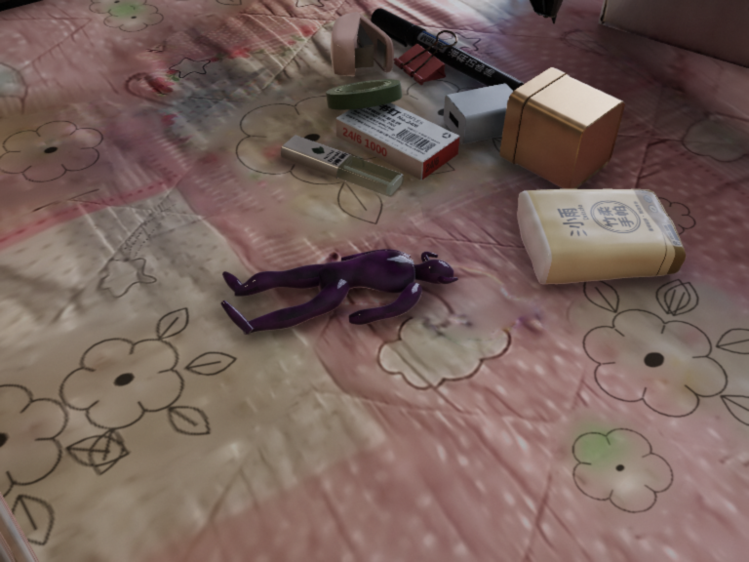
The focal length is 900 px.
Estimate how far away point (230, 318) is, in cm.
43.5
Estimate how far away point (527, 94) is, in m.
0.515
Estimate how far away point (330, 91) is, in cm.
57.3
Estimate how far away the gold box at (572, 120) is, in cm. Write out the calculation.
Real span ≈ 5.9 cm
Endpoints: (545, 178), (589, 85)
Span in pixels = sqrt((589 - 545)^2 + (178 - 85)^2) = 103 px
Depth = focal length * real span / span in pixels = 900 * 5.9 / 103 = 51.6 cm
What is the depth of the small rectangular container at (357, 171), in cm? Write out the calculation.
Real span ≈ 7.7 cm
Endpoints: (283, 144), (400, 187)
Span in pixels = sqrt((400 - 283)^2 + (187 - 144)^2) = 125 px
Depth = focal length * real span / span in pixels = 900 * 7.7 / 125 = 55.4 cm
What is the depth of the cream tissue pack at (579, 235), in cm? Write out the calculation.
Real span ≈ 8.0 cm
Endpoints: (521, 238), (676, 231)
Span in pixels = sqrt((676 - 521)^2 + (238 - 231)^2) = 155 px
Depth = focal length * real span / span in pixels = 900 * 8.0 / 155 = 46.5 cm
